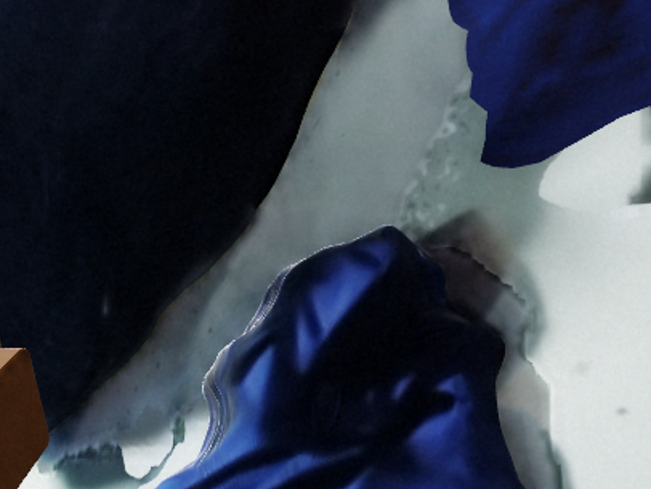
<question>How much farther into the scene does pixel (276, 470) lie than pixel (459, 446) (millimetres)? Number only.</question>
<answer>62</answer>
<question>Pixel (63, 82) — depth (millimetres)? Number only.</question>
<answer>552</answer>
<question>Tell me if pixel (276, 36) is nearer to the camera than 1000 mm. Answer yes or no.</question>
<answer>yes</answer>
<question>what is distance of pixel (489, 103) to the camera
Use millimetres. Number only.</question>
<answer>417</answer>
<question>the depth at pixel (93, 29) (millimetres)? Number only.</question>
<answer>571</answer>
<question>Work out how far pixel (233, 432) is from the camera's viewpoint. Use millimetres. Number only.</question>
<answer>485</answer>
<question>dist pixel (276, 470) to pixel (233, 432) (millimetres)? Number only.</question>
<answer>51</answer>
